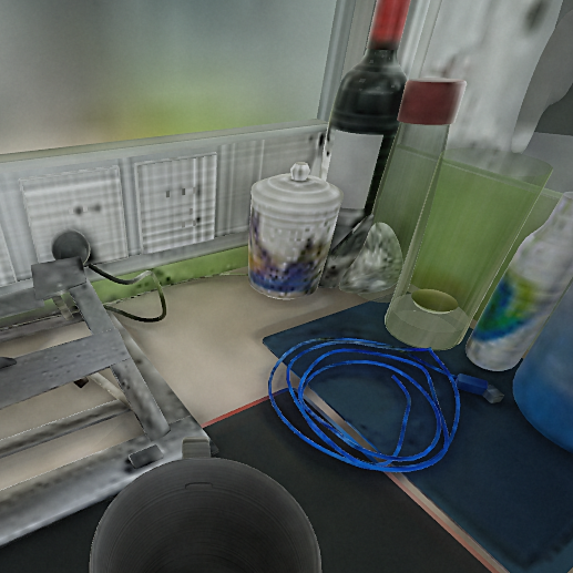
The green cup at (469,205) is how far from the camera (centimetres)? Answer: 39.9
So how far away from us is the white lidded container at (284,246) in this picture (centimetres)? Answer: 47.7
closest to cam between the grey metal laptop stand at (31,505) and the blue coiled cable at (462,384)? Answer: grey metal laptop stand
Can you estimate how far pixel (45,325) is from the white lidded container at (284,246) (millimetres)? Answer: 258
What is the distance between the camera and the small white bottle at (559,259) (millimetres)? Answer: 392
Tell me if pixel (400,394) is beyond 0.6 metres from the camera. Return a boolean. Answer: False
